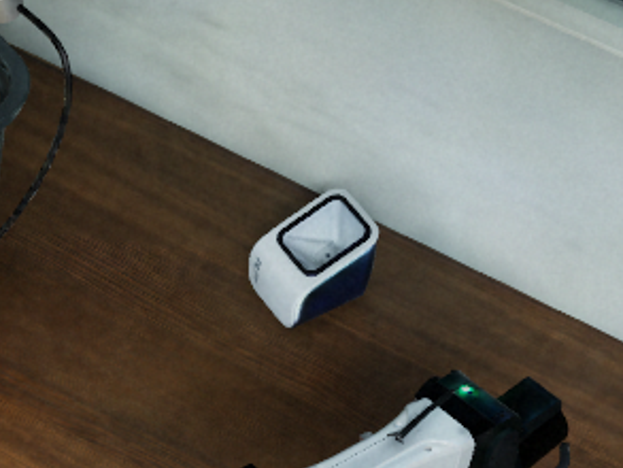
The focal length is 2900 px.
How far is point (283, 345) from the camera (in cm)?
295.8
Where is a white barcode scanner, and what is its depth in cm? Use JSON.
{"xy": [330, 226], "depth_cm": 297.5}
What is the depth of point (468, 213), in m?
2.962
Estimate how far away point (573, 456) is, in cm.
285.9
